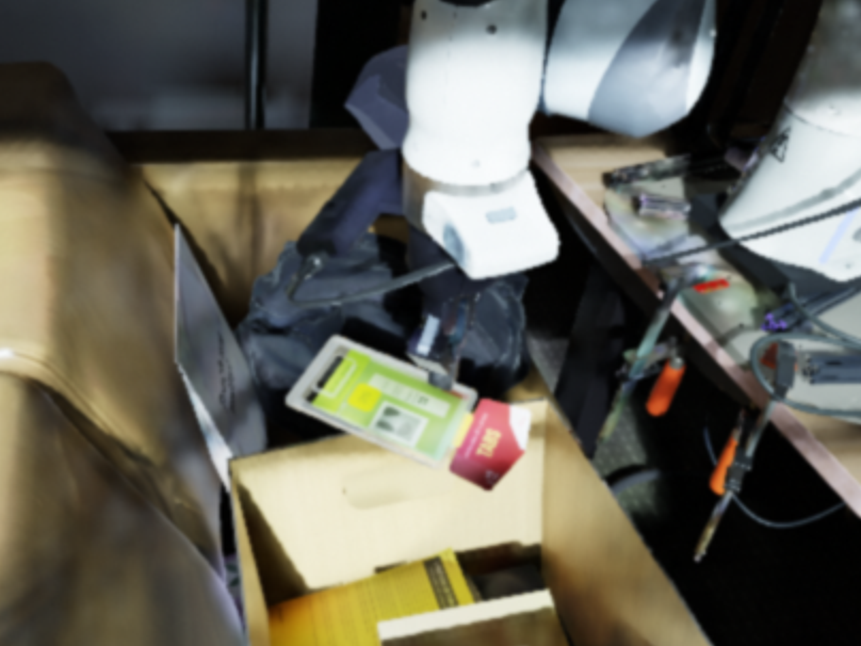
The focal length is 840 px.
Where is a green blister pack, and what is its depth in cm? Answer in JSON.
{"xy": [408, 399], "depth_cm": 72.0}
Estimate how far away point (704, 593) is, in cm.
150.8
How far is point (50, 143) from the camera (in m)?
0.89
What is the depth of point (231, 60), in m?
2.39
